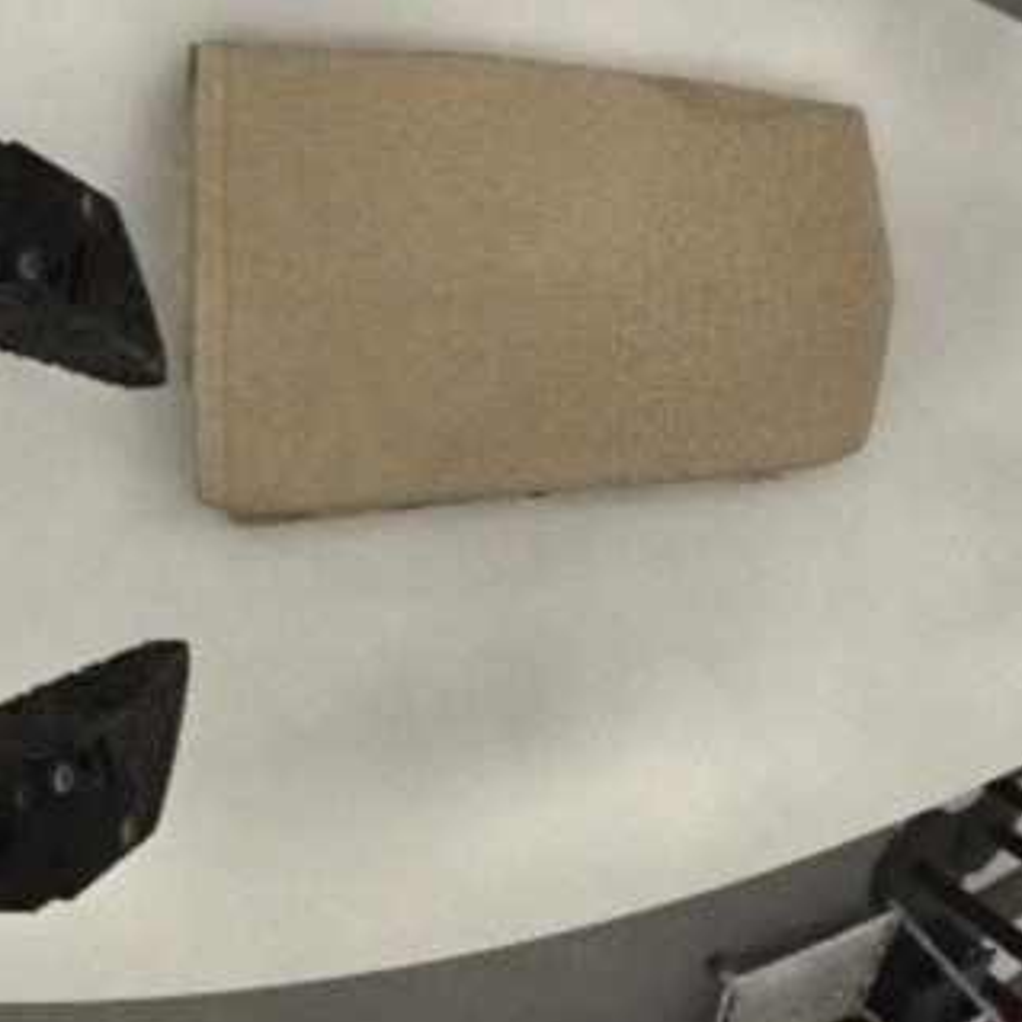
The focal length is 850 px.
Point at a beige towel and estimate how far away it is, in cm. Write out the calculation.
Location: (629, 341)
Opposite edges: (535, 60), (535, 495)
Size in the image = 495 - 60 = 435 px
Real size: about 19.0 cm
Distance from the camera = focal length * real size / size in the image = 850 * 19.0 / 435 = 37.1 cm
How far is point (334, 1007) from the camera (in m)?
1.38
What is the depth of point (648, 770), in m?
0.46
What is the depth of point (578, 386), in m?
0.36
